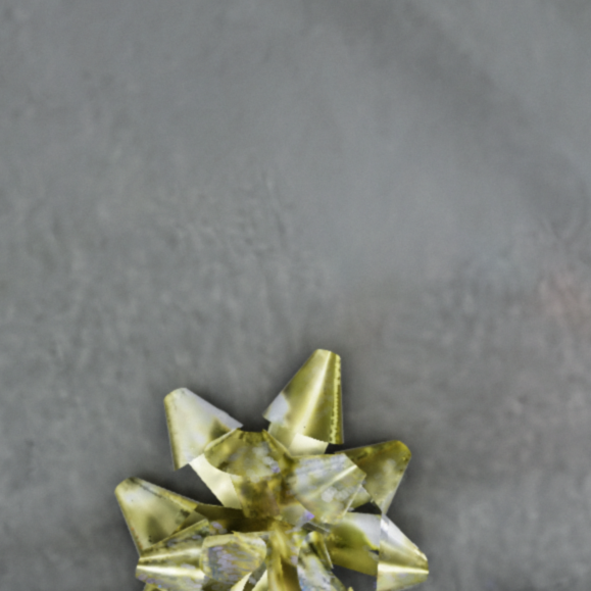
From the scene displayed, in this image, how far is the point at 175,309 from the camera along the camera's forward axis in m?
0.140

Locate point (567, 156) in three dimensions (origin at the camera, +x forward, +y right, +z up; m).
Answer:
(0.135, 0.062, 0.032)

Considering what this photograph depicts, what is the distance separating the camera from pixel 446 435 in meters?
0.148

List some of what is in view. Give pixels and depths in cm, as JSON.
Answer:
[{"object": "gold bow", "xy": [302, 531], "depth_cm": 13.3}]

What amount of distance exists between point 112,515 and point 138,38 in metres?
0.114

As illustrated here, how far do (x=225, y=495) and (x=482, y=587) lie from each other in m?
0.069

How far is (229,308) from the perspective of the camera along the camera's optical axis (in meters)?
0.141

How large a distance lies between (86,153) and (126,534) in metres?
0.093

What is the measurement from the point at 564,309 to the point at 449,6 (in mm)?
75

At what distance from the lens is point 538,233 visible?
14.2 cm

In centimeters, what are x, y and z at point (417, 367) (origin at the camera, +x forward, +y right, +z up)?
(14.5, 2.9, -1.7)

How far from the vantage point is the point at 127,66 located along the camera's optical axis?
13.0cm

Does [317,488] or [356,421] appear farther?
[356,421]

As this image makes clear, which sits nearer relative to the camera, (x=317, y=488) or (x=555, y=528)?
(x=317, y=488)

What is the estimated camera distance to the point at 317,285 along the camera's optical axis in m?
0.140

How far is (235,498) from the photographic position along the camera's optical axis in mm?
144

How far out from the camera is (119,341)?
141 millimetres
